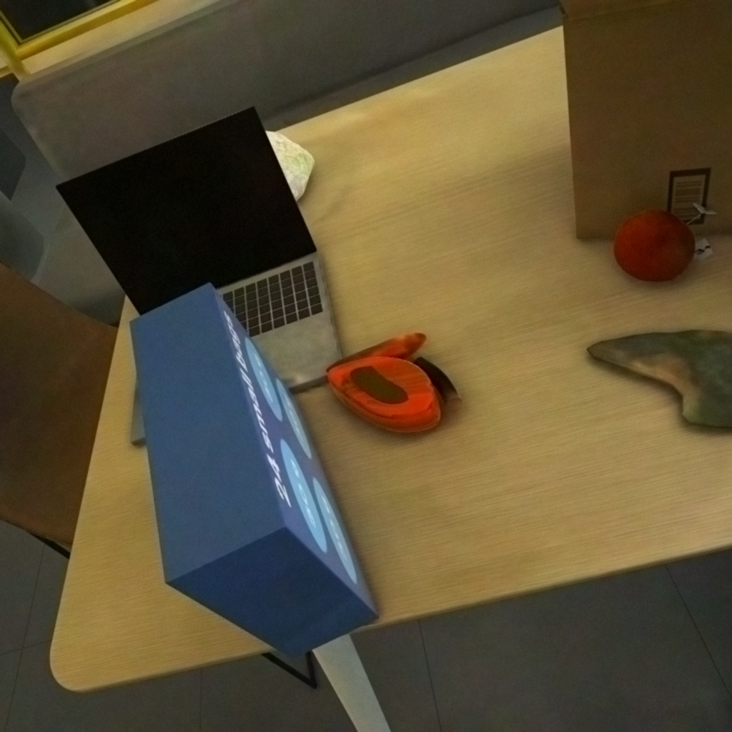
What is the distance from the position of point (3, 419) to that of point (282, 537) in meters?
1.067

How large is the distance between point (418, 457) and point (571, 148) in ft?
1.188

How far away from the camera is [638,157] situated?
630 mm

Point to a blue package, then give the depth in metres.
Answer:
(234, 430), 0.446 metres

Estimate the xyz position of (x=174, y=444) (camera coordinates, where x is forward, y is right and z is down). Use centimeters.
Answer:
(45.5, -14.2, 5.9)

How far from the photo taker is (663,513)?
51.4cm

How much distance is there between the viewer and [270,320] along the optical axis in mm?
797

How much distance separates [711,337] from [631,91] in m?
0.247

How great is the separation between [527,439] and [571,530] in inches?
3.85

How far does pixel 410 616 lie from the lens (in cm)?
52.7

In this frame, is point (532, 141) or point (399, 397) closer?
point (399, 397)

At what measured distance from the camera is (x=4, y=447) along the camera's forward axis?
3.947 feet

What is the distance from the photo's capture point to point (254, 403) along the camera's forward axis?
0.479 metres

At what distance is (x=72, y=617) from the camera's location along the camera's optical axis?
62.8cm

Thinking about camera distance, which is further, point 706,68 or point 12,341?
point 12,341

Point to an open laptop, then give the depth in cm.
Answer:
[181, 229], 82.3 cm

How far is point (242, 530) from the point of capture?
391 mm

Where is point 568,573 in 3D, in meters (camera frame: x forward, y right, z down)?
(0.508, 0.168, 0.172)

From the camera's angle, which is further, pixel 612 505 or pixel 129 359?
pixel 129 359
